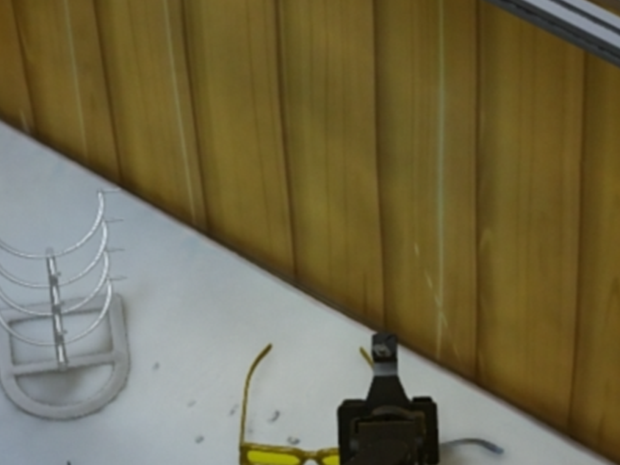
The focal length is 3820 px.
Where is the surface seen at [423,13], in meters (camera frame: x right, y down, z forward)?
(0.106, -0.206, 3.584)

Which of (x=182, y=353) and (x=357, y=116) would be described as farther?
(x=182, y=353)

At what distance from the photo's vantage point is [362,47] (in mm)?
3692

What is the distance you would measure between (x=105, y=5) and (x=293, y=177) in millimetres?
263

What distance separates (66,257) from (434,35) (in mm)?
701

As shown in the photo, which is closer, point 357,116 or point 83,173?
point 357,116

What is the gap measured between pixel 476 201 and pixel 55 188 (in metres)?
0.620

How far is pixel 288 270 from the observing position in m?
4.115

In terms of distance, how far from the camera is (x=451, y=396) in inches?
158.56

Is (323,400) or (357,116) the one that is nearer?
(357,116)

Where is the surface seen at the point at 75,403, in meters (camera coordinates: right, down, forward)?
(-0.248, 0.181, 4.043)

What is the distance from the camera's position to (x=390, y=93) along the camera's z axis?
372.0 centimetres

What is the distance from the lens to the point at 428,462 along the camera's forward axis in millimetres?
3887

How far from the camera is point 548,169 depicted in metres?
3.652

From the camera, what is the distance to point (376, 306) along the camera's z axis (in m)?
4.057

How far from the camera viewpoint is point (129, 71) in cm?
400.2

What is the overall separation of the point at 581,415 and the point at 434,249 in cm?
24.3
